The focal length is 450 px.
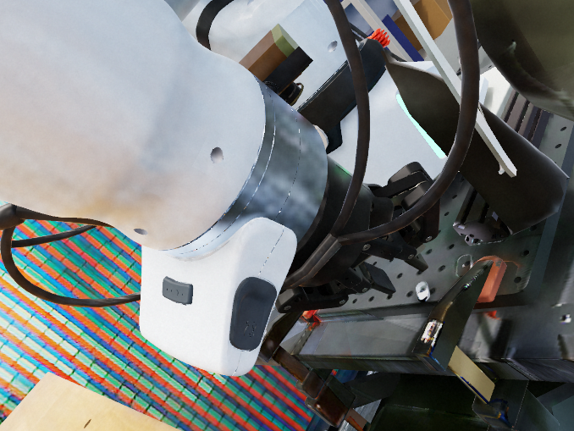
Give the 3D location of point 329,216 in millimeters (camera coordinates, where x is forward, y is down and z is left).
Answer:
(218, 0, -21)

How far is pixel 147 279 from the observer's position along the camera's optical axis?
0.714 feet

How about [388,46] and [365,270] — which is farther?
[388,46]

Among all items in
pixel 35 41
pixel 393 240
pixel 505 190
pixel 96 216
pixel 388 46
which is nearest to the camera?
pixel 35 41

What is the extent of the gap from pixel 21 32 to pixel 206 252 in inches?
3.99

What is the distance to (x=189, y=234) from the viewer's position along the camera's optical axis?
6.80 inches

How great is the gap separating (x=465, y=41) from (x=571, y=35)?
130mm

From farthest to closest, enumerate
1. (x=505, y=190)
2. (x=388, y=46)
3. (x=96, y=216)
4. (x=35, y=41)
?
(x=388, y=46) → (x=505, y=190) → (x=96, y=216) → (x=35, y=41)

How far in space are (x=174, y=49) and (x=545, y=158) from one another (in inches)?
11.54

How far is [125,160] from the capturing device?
138 millimetres

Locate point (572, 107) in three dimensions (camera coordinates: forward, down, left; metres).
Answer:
(0.221, -0.053, -0.142)

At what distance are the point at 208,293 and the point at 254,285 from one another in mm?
19

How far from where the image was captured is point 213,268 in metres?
0.186

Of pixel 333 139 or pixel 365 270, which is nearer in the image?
pixel 365 270

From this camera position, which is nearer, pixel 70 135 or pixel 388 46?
pixel 70 135

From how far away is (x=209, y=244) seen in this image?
181mm

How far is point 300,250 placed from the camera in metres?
0.216

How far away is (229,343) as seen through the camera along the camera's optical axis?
0.604 feet

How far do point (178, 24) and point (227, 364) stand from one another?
0.128 metres

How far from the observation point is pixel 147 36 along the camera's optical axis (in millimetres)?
134

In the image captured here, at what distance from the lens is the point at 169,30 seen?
143mm

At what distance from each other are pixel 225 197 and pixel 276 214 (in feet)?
0.089

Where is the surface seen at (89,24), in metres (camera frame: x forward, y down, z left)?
(0.120, -0.050, 0.052)
